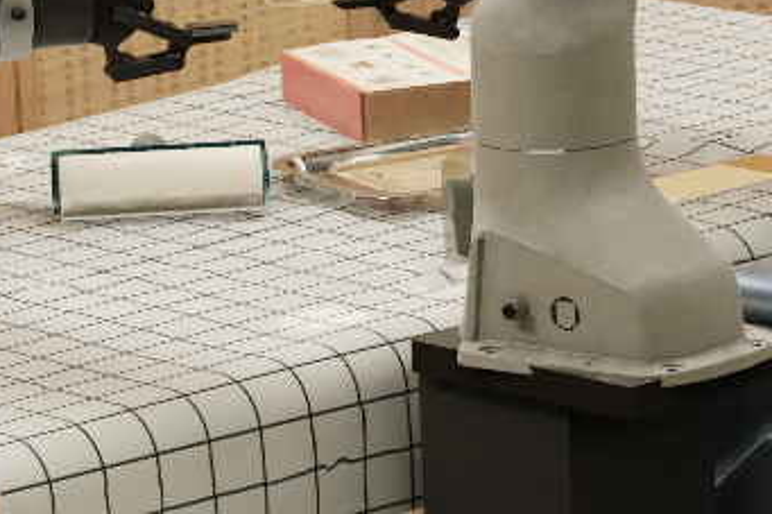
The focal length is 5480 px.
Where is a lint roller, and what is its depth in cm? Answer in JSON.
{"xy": [155, 184], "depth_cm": 416.3}
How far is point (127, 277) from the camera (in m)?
3.991
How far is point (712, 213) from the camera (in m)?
4.089
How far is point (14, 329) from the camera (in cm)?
386.6
